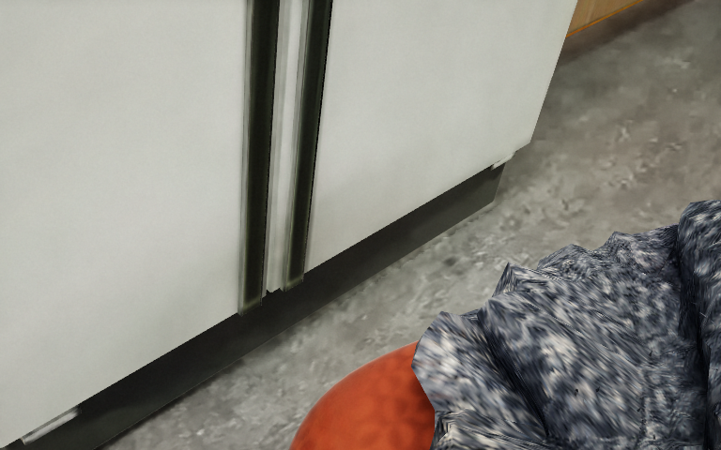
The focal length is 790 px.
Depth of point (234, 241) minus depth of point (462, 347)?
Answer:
By about 417 millimetres.
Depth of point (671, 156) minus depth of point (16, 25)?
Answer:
By about 950 millimetres.
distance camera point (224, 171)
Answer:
Looks like 739 millimetres.
